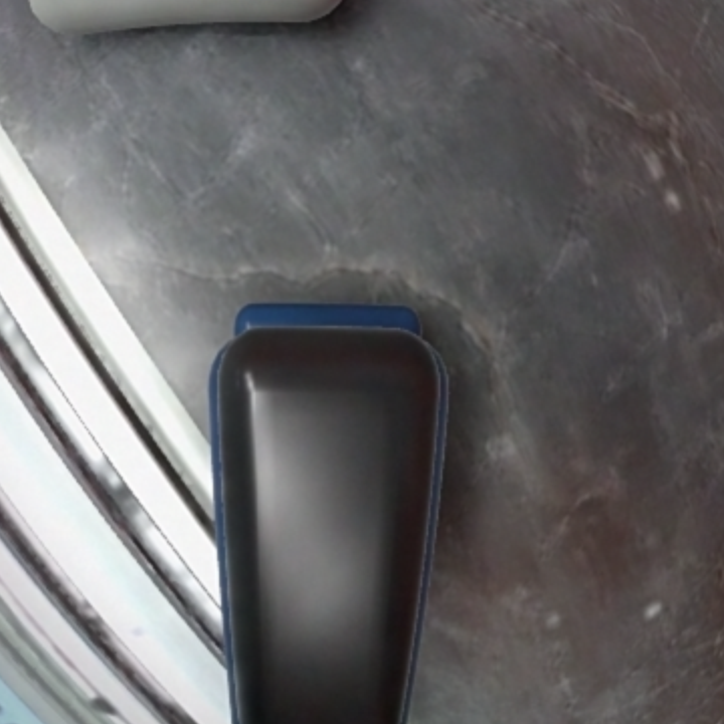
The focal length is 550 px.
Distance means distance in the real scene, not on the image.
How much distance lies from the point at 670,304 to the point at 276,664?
107 millimetres

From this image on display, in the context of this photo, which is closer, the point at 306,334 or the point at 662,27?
the point at 306,334

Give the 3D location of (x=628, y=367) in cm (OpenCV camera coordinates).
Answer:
(5.8, -0.1, 11.2)

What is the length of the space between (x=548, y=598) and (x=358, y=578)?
0.077 m

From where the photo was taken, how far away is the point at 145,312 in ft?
0.338

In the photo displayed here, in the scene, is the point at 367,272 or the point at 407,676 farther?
the point at 367,272

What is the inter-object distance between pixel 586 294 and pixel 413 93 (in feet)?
0.172

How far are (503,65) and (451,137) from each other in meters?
0.021

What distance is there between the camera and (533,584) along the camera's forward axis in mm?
118

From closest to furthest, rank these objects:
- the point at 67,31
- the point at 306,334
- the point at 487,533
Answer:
1. the point at 306,334
2. the point at 67,31
3. the point at 487,533

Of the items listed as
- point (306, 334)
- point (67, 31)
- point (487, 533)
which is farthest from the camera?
point (487, 533)

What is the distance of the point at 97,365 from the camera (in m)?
0.106

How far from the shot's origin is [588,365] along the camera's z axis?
0.111 meters

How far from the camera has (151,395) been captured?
111 millimetres

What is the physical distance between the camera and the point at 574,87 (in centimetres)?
10.2

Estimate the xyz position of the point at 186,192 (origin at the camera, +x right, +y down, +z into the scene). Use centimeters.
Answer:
(-3.3, -3.4, 10.0)

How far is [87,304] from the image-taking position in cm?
10.7

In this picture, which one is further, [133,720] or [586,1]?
[133,720]

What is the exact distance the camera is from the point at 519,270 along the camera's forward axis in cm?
10.7

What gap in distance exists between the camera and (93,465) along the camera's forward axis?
11.2 centimetres

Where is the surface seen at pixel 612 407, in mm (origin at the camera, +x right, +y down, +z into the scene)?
(55, 8, 113)

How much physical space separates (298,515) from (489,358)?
2.37 inches

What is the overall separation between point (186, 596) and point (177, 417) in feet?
0.148
